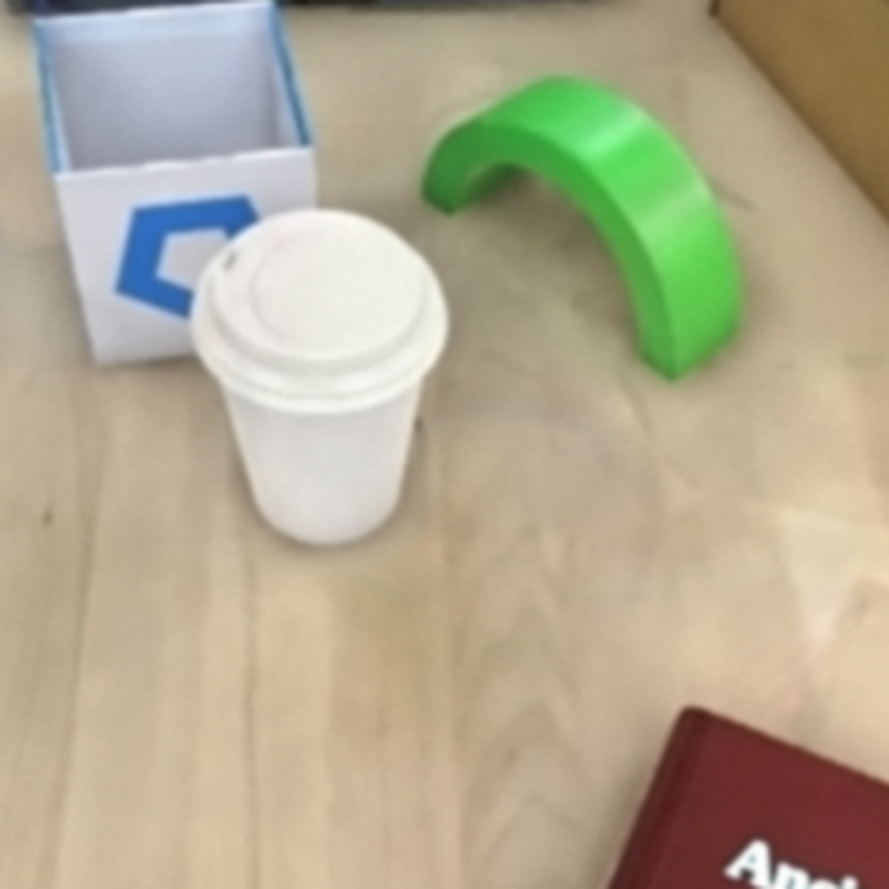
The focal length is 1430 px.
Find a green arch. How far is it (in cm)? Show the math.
Position in the image: (593, 119)
Edges: (477, 112), (738, 307)
Apparent size = sqrt((738 - 477)^2 + (307 - 112)^2) = 326 px
True size: about 13.0 cm
Depth = focal length * true size / apparent size = 1430 * 13.0 / 326 = 57.0 cm
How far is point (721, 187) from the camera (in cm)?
64.5
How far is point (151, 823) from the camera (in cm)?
45.9
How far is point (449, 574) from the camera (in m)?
0.519
